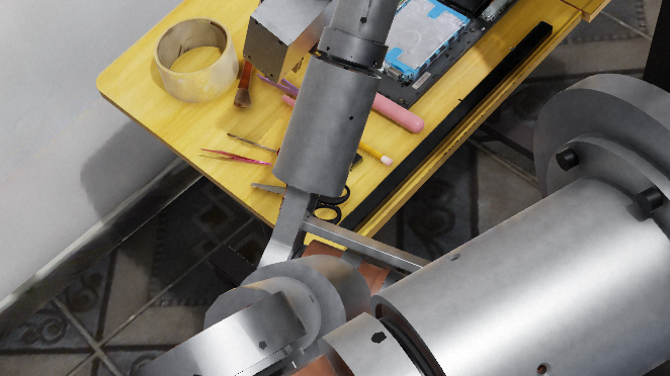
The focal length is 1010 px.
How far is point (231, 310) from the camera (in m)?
0.532
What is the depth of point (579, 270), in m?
0.436
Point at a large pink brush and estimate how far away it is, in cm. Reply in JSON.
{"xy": [407, 118], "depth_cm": 108.3}
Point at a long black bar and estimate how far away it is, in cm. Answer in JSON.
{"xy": [501, 73], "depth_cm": 109.5}
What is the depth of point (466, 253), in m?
0.462
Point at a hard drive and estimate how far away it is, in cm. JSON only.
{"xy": [416, 50], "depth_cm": 112.8}
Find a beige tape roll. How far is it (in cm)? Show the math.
Location: (199, 28)
Endpoints: (183, 19), (210, 99)
Span in the image = √((210 − 183)² + (99 − 19)²) = 84 px
Physical span ≈ 10.0 cm
Distance from the camera = focal length × physical span / span in the image = 1010 × 10.0 / 84 = 120.2 cm
